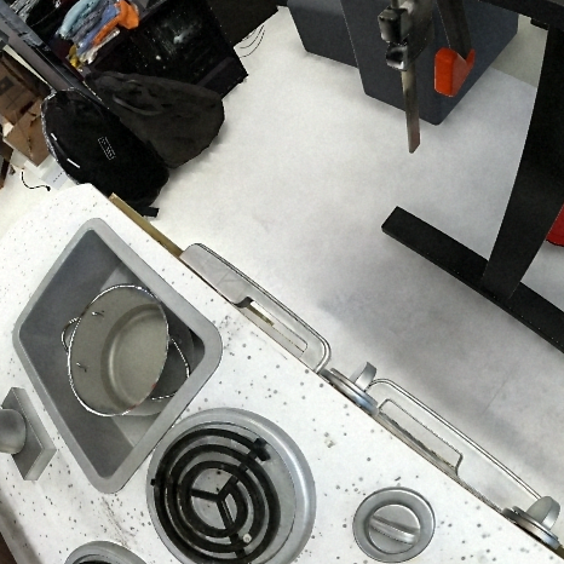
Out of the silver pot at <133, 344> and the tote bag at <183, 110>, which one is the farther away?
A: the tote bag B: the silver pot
A
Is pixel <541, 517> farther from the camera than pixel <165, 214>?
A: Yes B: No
B
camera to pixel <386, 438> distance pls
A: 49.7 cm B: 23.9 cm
B
